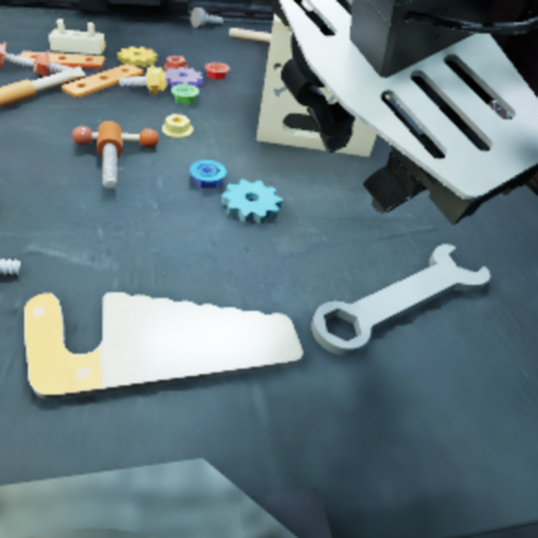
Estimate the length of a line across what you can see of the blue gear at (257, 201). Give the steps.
True size ≈ 5.5 cm
Endpoints: (221, 201), (282, 201)
Size in pixels = 282 - 221 = 61 px
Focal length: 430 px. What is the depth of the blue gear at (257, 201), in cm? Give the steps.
Distance from the camera = focal length * true size / size in pixels = 430 * 5.5 / 61 = 38.8 cm
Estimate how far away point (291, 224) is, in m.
0.379
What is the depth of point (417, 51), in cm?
17.0
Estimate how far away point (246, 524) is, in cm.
17.1
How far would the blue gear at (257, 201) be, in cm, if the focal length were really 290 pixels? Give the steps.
Distance from the camera = focal length * true size / size in pixels = 290 * 5.5 / 61 = 26.1 cm
